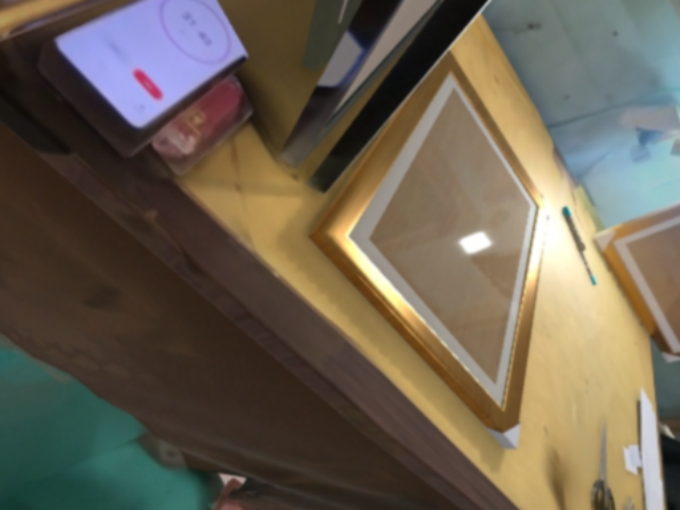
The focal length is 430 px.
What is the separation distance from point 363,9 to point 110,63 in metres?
0.16

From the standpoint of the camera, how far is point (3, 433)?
2.546 ft

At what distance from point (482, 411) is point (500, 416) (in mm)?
37

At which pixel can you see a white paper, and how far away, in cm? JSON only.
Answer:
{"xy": [648, 436], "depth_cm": 83.4}

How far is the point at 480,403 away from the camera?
46.1 centimetres

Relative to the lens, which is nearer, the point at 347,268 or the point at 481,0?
the point at 481,0

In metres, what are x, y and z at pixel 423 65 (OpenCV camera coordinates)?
(0.054, -0.120, 0.271)

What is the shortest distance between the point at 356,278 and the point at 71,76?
9.88 inches

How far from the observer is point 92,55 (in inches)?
10.71

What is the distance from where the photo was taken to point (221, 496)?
1.04m

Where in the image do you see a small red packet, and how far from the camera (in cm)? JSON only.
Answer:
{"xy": [197, 129], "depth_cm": 32.0}

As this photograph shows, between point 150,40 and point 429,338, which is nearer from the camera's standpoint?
point 150,40

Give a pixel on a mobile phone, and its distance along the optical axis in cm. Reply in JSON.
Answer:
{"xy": [186, 36], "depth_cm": 32.3}

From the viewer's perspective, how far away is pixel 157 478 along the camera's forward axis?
867 mm

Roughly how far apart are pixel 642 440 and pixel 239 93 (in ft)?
3.08

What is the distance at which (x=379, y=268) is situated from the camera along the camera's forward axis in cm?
42.4

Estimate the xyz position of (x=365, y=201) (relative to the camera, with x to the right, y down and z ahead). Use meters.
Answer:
(0.027, -0.054, 0.433)

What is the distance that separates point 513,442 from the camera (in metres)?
0.48

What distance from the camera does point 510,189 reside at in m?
0.70

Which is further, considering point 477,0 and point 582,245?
point 582,245
